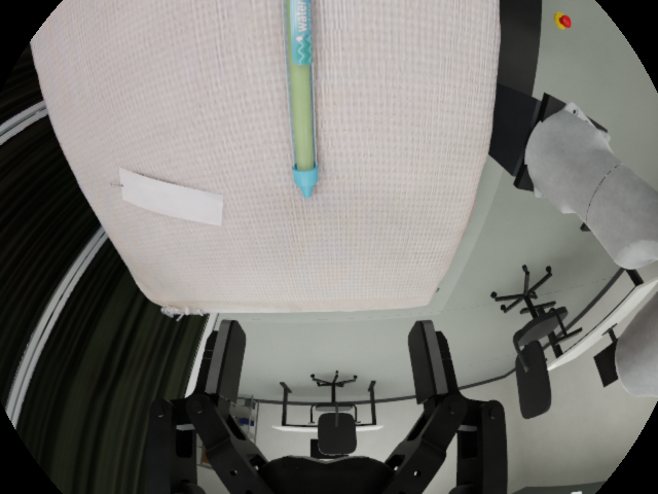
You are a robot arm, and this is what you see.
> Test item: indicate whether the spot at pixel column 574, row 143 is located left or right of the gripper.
right
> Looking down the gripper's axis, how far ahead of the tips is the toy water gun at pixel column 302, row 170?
~222 millimetres
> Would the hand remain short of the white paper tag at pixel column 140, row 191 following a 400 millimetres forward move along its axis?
no
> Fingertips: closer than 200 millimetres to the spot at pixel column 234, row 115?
no
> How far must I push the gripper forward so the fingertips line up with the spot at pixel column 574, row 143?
~181 millimetres
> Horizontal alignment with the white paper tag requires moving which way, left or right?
left
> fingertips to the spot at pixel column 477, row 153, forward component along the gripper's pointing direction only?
~255 millimetres
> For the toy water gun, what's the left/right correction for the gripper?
32 millimetres to the left
